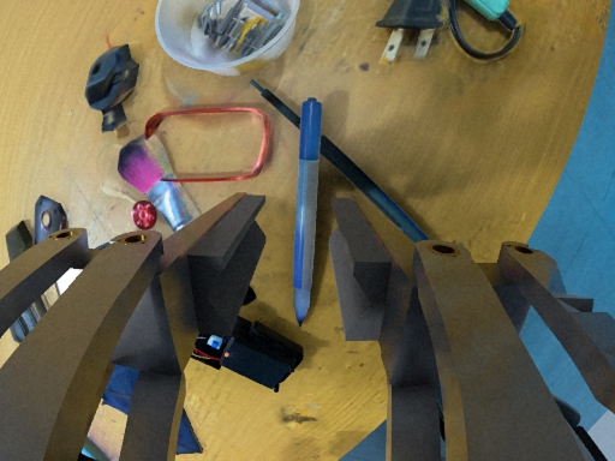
Find the distance between the translucent plastic cup at [180, 16] and the blue marker pen at [300, 306].
[1] 82 mm
[2] 170 mm
[3] 352 mm
[4] 40 mm
=> 2
Need depth of the blue marker pen at [300, 306] from the camera.
[1] 160 mm
[2] 95 mm
[3] 57 mm
=> 1
Range to the makeup brush at [153, 163]?
[1] 143 mm
[2] 95 mm
=> 1
What's the camera's distance to the translucent plastic cup at [180, 16]?
[1] 229 mm
[2] 61 mm
[3] 443 mm
[4] 118 mm
=> 4
So how far away from us is the surface at [476, 292] in this picture?
[1] 32 mm
[2] 18 mm
=> 1
Let me know the depth of the surface at [488, 413]. [millimetres]
=> 16 mm.
In the actual world, the surface at [175, 213] is how far from the makeup brush at [153, 163]?
[1] 19 mm
[2] 30 mm
=> 2
What distance is there between the surface at [250, 329] and the surface at [488, 413]?
[1] 162 mm
[2] 82 mm
=> 1
